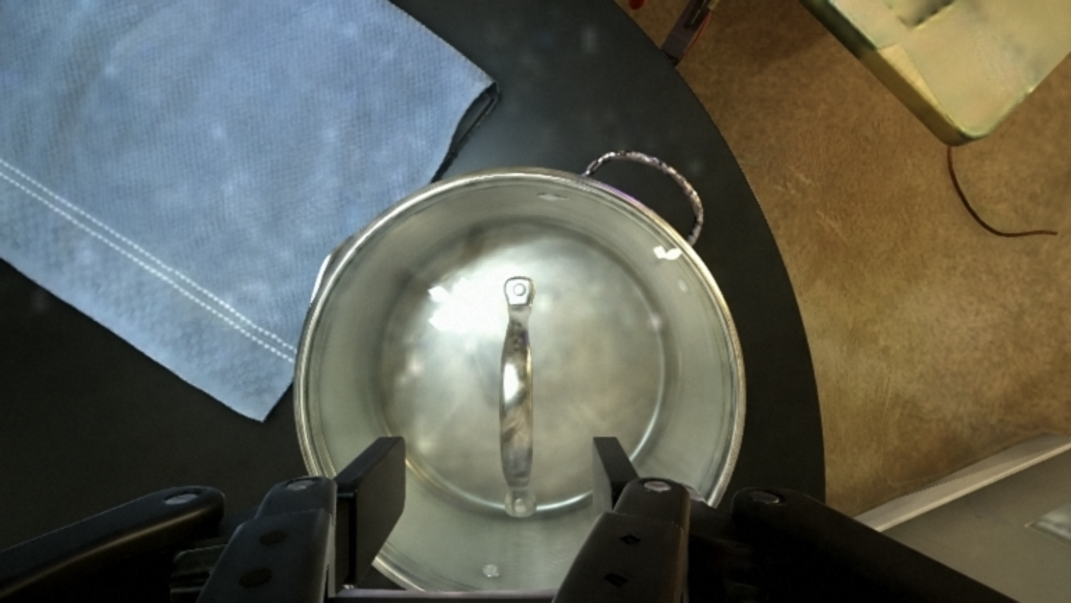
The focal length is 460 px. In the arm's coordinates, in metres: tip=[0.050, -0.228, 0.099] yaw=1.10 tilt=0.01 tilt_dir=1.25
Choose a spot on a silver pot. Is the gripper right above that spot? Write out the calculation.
Silver pot: pixel (693, 198)
Going straight down, the gripper lands at: (509, 418)
Gap right in the picture ≈ 0.107 m
Gap up in the picture ≈ 0.112 m
Picture right, in the arm's axes = (cos(yaw), sin(yaw)) = (cos(1.10), sin(1.10)) = (0.454, 0.891)
Picture up, in the arm's axes = (-sin(yaw), cos(yaw)) = (-0.891, 0.454)
Move = gap right × picture right + gap up × picture up = 0.107 × (0.454, 0.891) + 0.112 × (-0.891, 0.454) = (-0.051, 0.146) m
New position = tip + move = (0.050, -0.228) + (-0.051, 0.146) = (-0.001, -0.082) m
Length of the move = √((-0.051)² + 0.146²) = 0.155 m
Lined up (within 0.02 m)? 0.155 ≥ 0.02, so no
